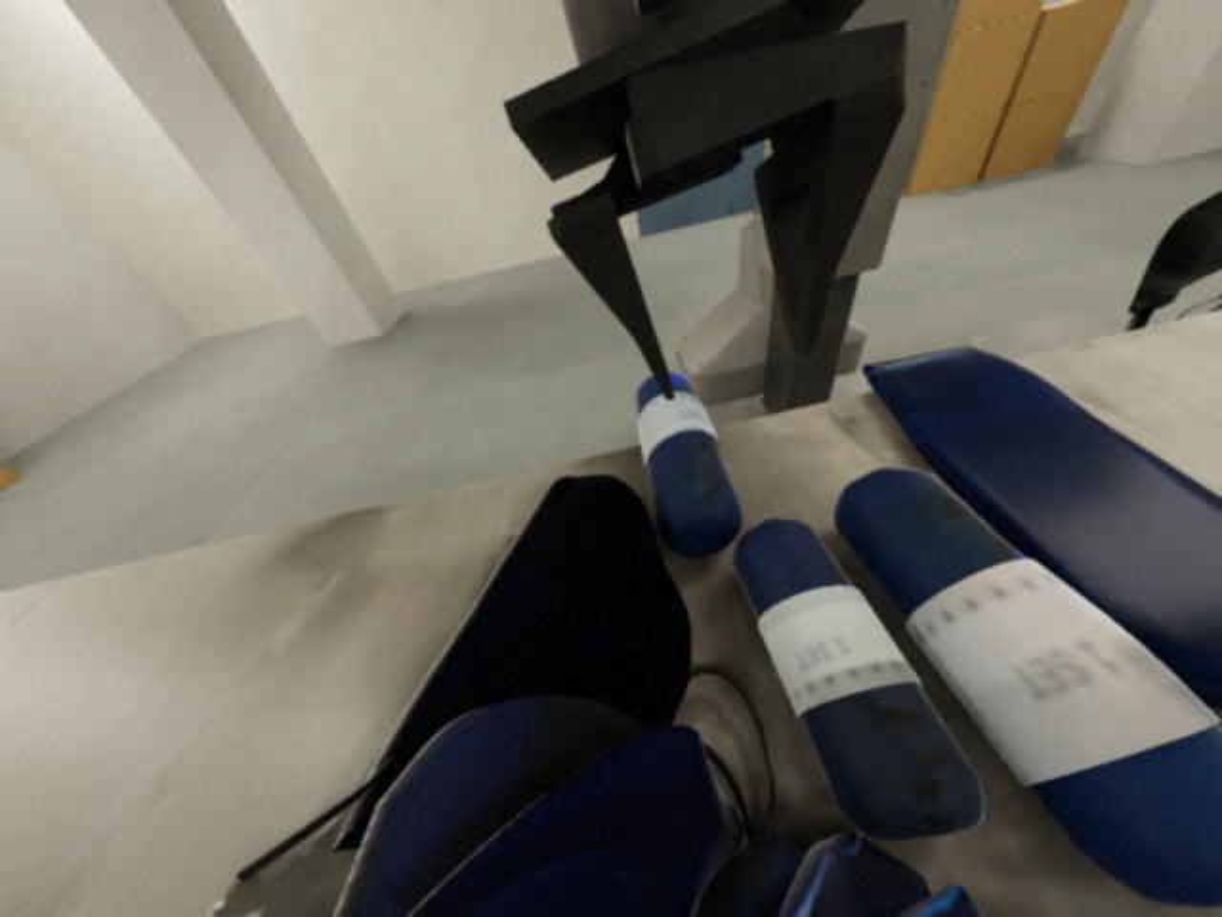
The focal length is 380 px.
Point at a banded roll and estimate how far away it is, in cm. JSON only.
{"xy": [888, 717], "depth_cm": 11.0}
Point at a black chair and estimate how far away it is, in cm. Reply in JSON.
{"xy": [1182, 249], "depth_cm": 65.9}
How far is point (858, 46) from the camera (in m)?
0.10
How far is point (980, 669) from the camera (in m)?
0.12
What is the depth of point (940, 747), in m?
0.10
